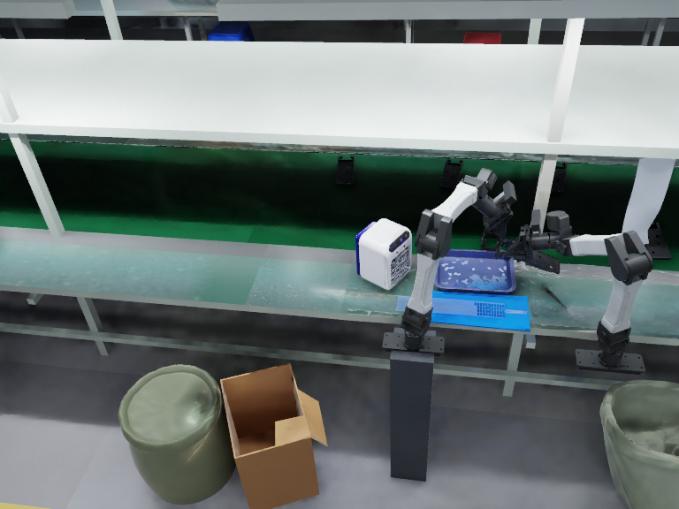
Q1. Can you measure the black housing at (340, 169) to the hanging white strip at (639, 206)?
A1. Approximately 1.31 meters

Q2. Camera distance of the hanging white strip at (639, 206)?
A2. Approximately 2.10 meters

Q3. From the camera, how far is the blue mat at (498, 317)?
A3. Approximately 2.11 meters

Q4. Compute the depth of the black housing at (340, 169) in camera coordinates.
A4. Approximately 2.90 meters

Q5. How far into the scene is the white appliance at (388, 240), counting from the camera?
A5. Approximately 2.13 meters

